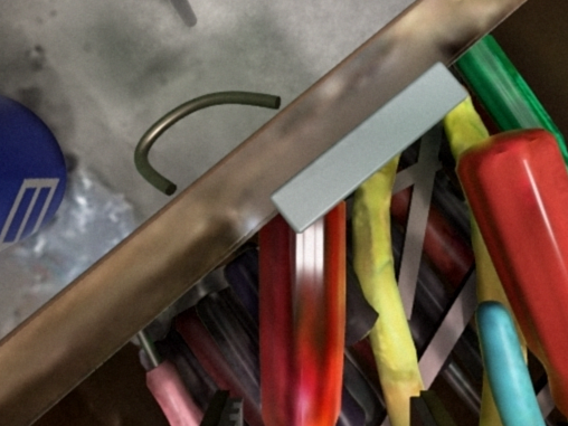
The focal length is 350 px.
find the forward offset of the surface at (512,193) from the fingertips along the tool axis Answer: Roughly 0.006 metres ahead of the tips.
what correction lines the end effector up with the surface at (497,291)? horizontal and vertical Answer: Needs 0.063 metres right and 0.020 metres up to point at the surface at (497,291).
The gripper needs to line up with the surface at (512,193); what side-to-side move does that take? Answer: Best guess: 0.052 metres right.
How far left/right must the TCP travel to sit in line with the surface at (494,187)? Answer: 0.048 metres right, roughly.
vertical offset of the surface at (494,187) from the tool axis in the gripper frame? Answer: Moving 0.058 metres up aligns it.
